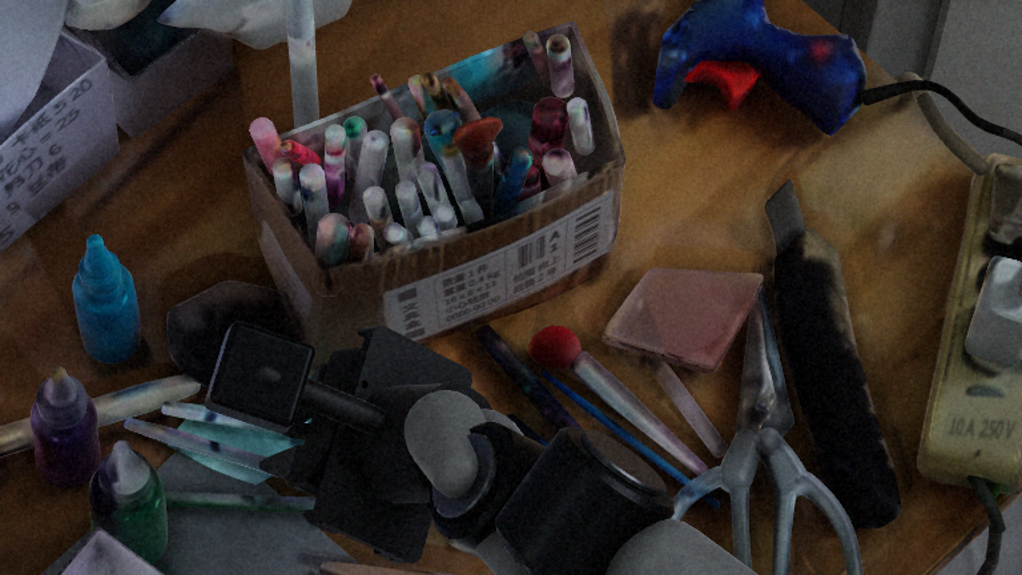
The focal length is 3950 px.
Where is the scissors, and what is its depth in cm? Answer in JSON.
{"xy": [765, 369], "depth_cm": 204.2}
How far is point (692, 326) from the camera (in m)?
2.047
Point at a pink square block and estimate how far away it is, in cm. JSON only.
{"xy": [687, 333], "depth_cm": 204.5}
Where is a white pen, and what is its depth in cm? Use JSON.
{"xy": [228, 453], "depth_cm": 201.0}
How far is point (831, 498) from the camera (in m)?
1.985
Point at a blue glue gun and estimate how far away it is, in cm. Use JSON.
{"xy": [744, 37], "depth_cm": 211.8}
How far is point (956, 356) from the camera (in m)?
2.028
